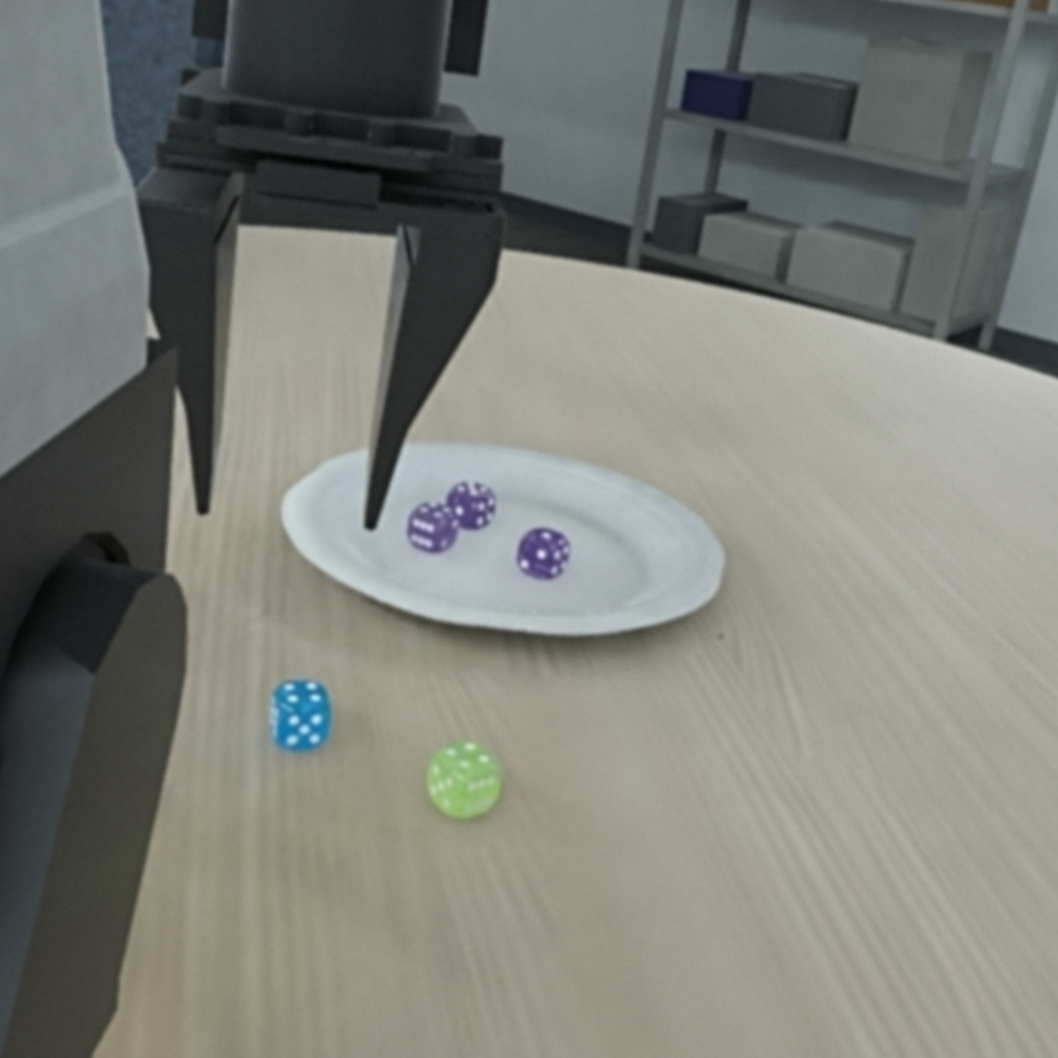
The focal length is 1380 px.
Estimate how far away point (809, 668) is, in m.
0.45
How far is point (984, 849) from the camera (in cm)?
36.5
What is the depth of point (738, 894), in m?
0.33
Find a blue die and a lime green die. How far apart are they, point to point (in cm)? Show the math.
Blue die: pixel (298, 701), depth ≈ 36.2 cm
Lime green die: pixel (459, 779), depth ≈ 34.2 cm
Gap in the image plane ≈ 4.6 cm
Depth gap = 36.2 − 34.2 = 2.0 cm
Distance = √(gap in the image plane² + depth gap²) = √(4.6² + 2.0²) = 5.0 cm
